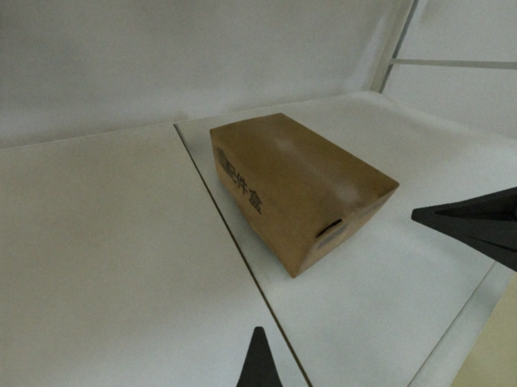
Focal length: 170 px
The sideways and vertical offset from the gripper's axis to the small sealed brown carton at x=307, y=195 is 3.9 cm right and 6.8 cm up.
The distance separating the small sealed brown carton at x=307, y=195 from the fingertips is 9.6 cm.
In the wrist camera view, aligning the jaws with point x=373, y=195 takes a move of 9.6 cm right and 6.7 cm up.
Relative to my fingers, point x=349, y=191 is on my right.
